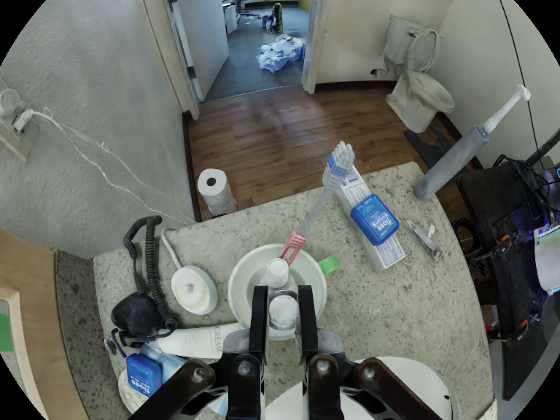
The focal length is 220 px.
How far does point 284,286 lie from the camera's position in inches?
6.22

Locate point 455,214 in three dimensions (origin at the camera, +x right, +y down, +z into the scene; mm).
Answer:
(1286, 29, 1227)

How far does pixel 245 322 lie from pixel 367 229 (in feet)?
0.508

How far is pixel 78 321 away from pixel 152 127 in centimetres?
75.6

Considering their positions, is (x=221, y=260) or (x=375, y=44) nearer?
(x=221, y=260)

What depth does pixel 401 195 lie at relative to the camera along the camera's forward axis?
290 mm

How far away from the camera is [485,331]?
0.658 ft

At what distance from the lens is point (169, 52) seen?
0.931 meters

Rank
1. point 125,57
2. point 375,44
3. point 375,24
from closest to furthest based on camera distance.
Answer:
point 125,57 → point 375,24 → point 375,44

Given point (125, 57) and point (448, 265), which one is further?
point (125, 57)

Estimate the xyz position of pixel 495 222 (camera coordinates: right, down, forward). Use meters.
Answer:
(0.503, 0.028, 0.327)

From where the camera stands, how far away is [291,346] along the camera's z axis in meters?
0.210

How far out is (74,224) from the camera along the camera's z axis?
0.225 m

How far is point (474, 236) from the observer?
48.9 centimetres

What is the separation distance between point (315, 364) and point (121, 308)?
230 mm

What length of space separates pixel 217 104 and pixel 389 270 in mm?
1720

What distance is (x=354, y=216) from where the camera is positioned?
23.0cm
